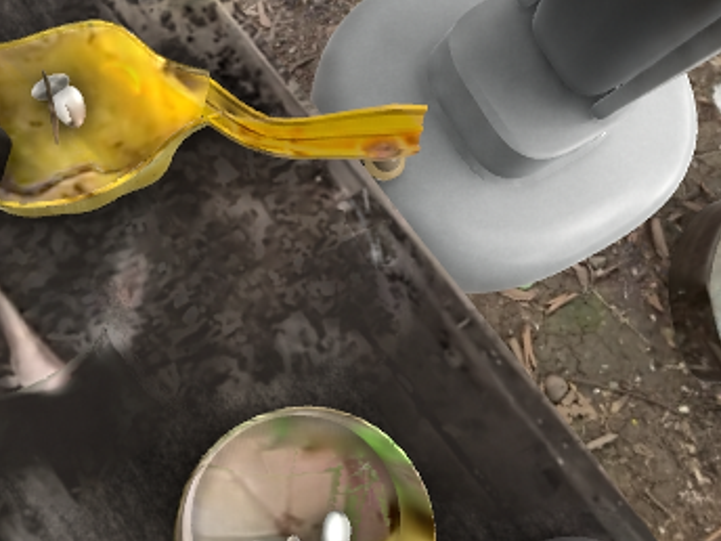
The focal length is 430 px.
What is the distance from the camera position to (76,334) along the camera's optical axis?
0.597 ft

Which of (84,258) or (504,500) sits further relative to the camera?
(504,500)

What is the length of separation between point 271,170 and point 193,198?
4.3 centimetres

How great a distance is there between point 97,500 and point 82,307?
0.10 meters

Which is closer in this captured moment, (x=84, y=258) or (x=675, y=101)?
(x=84, y=258)

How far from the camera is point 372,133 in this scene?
19.2 centimetres

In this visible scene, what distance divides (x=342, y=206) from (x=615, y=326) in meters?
0.98

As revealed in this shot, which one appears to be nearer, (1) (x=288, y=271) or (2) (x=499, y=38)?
(1) (x=288, y=271)

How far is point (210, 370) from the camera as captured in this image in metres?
0.20

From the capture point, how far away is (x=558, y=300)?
3.434ft

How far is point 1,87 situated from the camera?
0.587ft

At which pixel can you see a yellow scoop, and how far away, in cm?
(122,72), 19.6 cm

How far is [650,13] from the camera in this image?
456mm

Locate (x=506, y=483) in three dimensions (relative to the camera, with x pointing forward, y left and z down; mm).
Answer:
(233, -63, 104)

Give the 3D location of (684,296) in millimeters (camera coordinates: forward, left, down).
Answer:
(1087, -600, 59)

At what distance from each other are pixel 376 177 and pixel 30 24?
1.716 ft

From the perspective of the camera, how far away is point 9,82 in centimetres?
17.9

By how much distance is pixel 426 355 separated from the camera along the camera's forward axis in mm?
231
